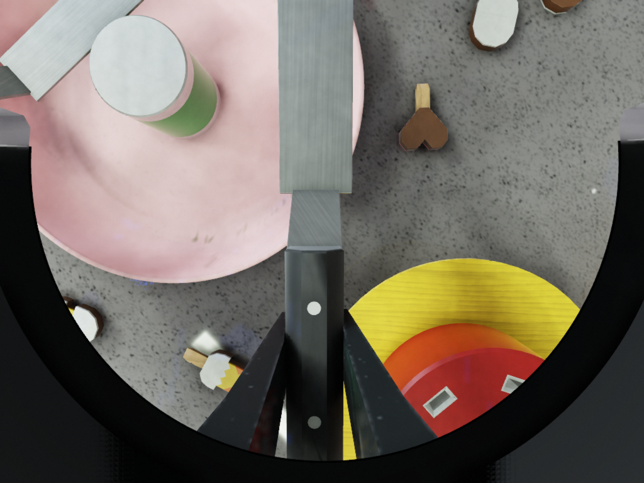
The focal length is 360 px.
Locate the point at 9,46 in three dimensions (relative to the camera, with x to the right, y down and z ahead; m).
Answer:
(-0.189, -0.118, 0.215)

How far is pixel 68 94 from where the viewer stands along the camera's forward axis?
0.765 feet

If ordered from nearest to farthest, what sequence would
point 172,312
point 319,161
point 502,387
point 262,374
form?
point 262,374
point 319,161
point 502,387
point 172,312

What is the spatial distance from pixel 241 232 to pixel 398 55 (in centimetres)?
15.7

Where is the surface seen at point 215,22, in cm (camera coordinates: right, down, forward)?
(-6.8, -14.0, 22.8)

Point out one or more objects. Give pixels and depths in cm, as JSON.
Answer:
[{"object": "white oblong toy", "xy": [489, 28], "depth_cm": 22.6}, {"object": "heart", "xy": [417, 131], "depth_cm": 23.2}, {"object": "utensil", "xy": [319, 243], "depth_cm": 11.5}, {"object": "tin", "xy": [166, 77], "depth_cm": 17.3}]

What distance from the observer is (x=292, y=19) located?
0.132 metres

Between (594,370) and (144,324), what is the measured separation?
279mm

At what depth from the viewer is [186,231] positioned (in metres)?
0.240

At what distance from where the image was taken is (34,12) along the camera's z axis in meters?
0.218

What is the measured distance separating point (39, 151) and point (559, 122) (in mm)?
342

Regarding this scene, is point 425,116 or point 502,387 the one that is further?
point 425,116

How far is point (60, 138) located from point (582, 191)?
1.156 ft

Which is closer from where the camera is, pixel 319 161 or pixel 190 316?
pixel 319 161

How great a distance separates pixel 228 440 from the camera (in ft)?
0.248

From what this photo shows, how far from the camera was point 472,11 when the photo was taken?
0.765 ft

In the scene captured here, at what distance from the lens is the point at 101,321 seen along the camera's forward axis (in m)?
0.249

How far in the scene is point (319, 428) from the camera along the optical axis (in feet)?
0.352
